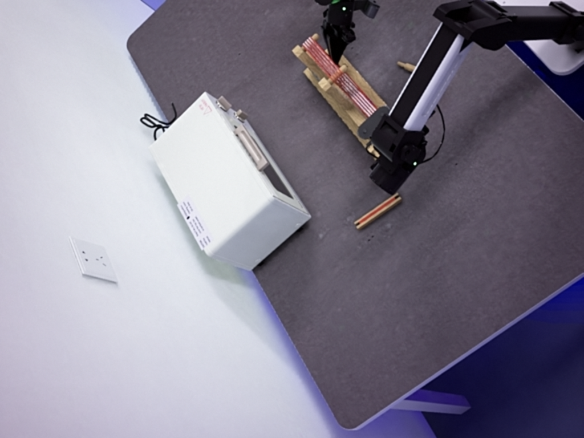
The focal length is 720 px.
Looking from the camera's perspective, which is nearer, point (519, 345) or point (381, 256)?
point (381, 256)

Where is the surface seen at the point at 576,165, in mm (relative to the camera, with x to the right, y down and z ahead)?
(562, -105, 1420)

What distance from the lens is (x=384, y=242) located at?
159.0cm

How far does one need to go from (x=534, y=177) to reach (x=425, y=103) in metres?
0.358

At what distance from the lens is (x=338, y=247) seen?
164.5 centimetres

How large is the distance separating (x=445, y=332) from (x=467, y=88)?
0.537 metres

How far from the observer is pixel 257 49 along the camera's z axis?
1921mm

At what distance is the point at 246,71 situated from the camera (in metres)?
1.921

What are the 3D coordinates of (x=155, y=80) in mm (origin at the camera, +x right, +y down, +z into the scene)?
(-395, -403, 2090)

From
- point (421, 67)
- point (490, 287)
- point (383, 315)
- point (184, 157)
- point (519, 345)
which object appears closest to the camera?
point (421, 67)

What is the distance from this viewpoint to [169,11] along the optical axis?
2134 millimetres

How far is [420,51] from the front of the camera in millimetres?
1666

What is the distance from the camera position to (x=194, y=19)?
2.071 meters

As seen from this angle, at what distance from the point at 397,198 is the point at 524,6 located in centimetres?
48.7

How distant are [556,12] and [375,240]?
59.1 centimetres

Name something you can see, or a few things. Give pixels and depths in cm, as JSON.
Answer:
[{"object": "white toaster oven", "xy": [230, 217], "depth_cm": 156.7}, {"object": "shuttle", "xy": [373, 217], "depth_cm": 161.2}, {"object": "warp", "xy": [318, 52], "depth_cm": 159.1}]

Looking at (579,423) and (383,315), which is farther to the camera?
(579,423)

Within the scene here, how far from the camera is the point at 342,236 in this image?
1646mm
